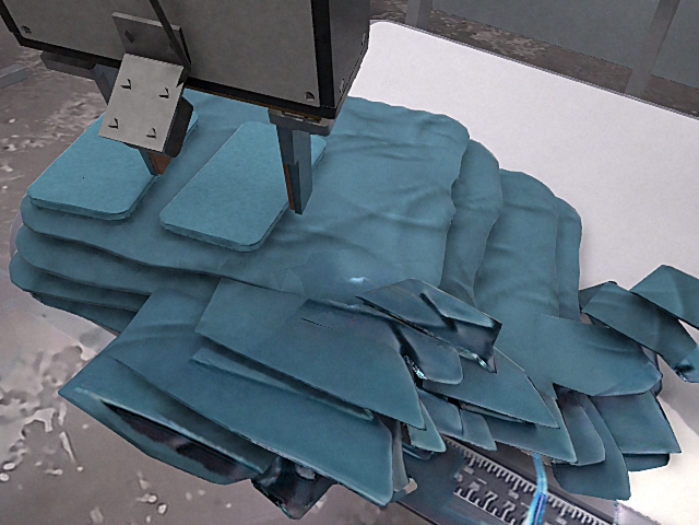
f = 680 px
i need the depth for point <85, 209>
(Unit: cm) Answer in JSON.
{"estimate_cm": 36}

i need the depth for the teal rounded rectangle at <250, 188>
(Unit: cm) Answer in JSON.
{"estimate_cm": 39}

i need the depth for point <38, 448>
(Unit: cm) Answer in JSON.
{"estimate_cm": 118}

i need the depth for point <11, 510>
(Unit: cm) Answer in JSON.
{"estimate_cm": 109}

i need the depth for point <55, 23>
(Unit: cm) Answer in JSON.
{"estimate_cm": 27}

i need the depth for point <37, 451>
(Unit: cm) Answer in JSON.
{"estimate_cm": 118}

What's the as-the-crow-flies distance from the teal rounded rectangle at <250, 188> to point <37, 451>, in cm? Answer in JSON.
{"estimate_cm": 99}

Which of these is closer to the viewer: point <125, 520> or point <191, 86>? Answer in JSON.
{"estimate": "point <191, 86>"}

